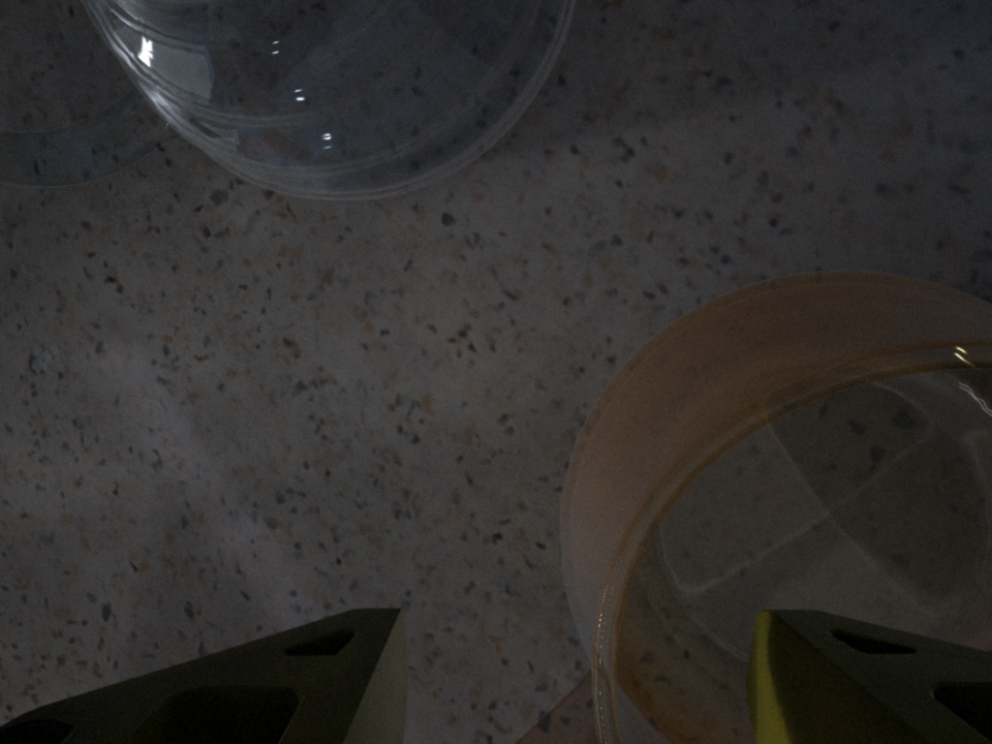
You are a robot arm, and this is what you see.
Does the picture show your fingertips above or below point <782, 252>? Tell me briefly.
In the picture, the fingertips are below point <782, 252>.
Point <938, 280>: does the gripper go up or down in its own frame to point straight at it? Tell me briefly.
You'd move up.
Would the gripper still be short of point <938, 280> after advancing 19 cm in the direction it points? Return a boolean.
false
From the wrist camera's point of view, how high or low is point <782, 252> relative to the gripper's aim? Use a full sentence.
The up/down offset of point <782, 252> from the tool axis, in the end effector's frame, is 2.5 cm up.
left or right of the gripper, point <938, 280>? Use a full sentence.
For alignment with point <938, 280>, the direction of travel is right.
